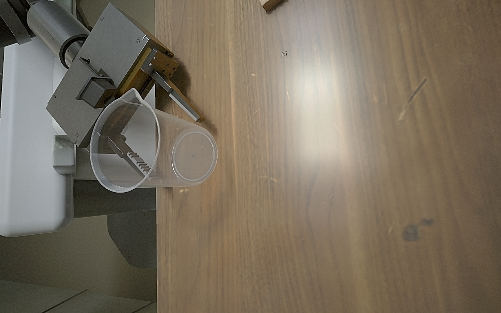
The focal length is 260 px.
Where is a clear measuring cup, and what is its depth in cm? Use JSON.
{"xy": [165, 156], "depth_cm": 20.8}
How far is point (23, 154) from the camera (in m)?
0.451
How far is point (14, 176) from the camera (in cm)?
44.0
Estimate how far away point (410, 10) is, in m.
0.223
